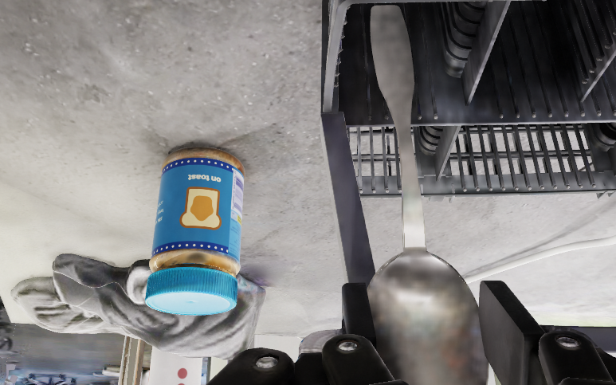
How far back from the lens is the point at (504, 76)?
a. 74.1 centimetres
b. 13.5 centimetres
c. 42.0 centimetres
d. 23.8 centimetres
d. 23.8 centimetres
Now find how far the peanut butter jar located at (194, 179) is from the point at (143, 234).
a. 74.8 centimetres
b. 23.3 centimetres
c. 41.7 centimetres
b. 23.3 centimetres
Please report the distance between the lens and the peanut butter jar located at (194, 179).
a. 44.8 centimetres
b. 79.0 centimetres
a. 44.8 centimetres
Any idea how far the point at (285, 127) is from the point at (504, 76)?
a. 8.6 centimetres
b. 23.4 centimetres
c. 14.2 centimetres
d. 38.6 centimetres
b. 23.4 centimetres
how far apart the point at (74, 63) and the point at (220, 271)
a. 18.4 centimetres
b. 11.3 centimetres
a. 18.4 centimetres
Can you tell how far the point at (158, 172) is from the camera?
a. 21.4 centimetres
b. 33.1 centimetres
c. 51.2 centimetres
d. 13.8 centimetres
c. 51.2 centimetres
